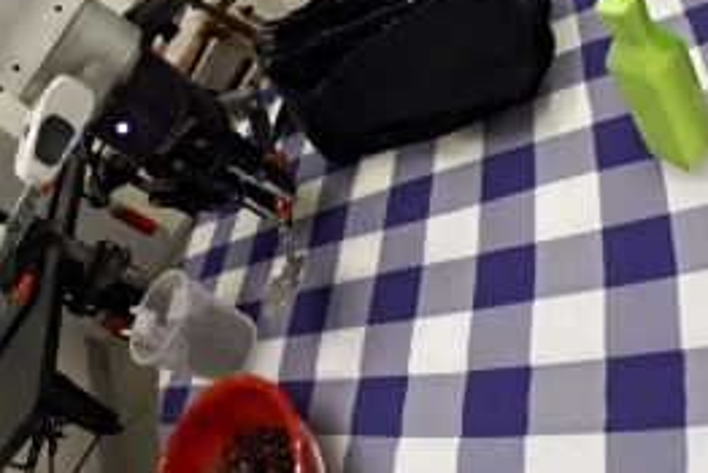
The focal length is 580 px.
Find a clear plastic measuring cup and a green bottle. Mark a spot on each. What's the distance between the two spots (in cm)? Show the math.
Clear plastic measuring cup: at (195, 317), depth ≈ 43.3 cm
Green bottle: at (668, 90), depth ≈ 24.3 cm
Difference in the image plane ≈ 30.1 cm
Depth difference = 43.3 − 24.3 = 19.0 cm
Total distance = √(difference in the image plane² + depth difference²) = √(30.1² + 19.0²) = 35.6 cm
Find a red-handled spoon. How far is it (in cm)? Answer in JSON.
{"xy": [282, 285], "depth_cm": 42.2}
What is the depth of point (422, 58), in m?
0.39
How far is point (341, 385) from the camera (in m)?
0.40
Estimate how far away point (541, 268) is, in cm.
33.3
